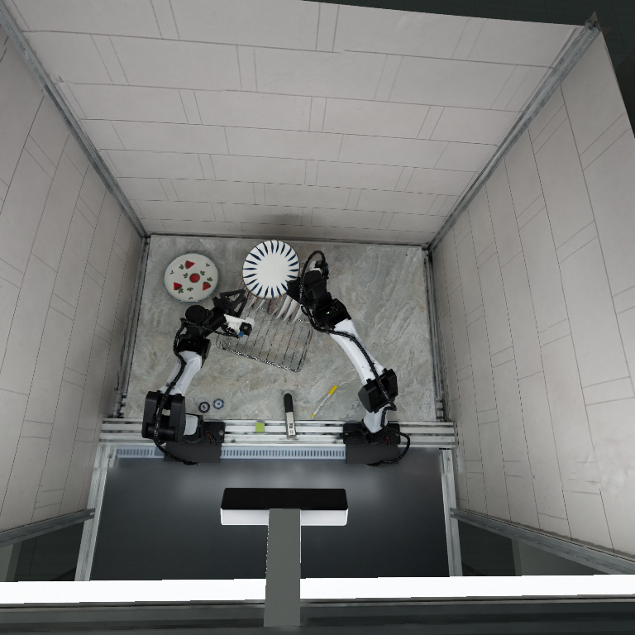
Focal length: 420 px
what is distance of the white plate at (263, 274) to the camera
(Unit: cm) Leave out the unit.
137.9
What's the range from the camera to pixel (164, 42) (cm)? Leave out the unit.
91.7
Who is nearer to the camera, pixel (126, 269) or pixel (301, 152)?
pixel (301, 152)
